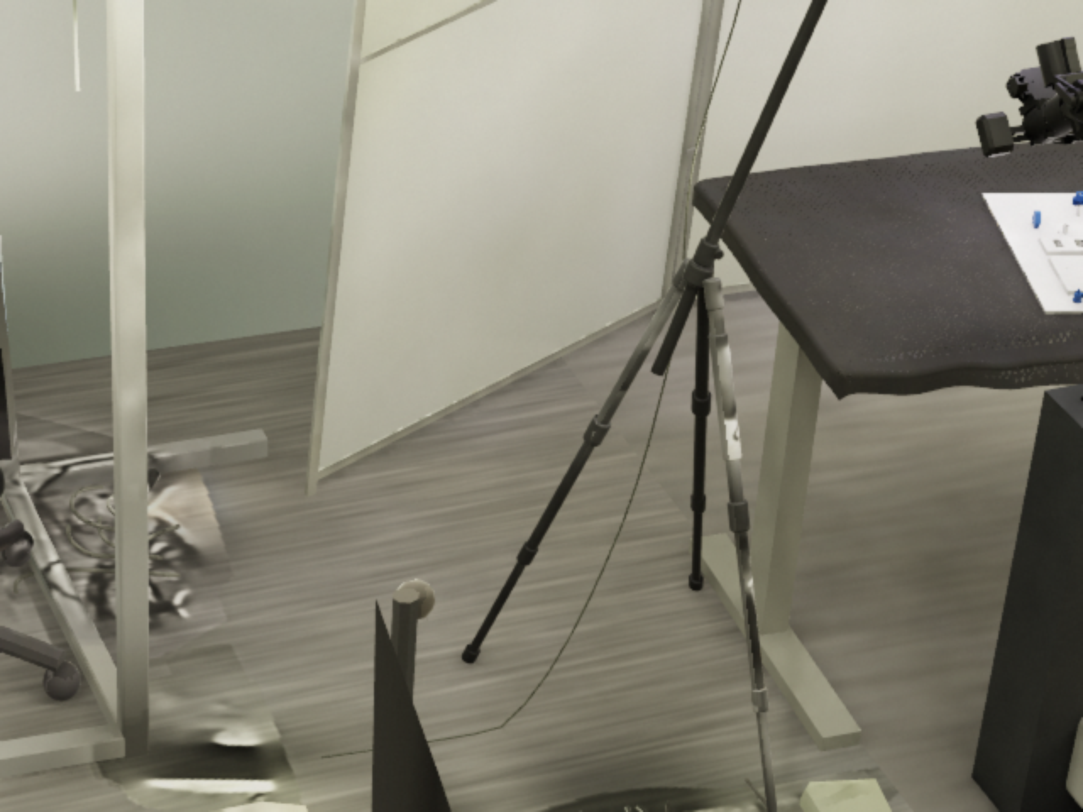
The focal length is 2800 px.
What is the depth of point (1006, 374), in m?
4.23
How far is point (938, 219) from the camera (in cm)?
457.5
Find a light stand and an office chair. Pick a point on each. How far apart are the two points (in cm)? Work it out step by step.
Light stand: at (711, 318), depth ≈ 415.9 cm
Office chair: at (58, 679), depth ≈ 453.0 cm
Gap in the image plane ≈ 118.1 cm
Depth gap = 453.0 - 415.9 = 37.1 cm
Distance = √(gap in the image plane² + depth gap²) = √(118.1² + 37.1²) = 123.8 cm
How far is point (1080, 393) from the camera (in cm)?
414.4
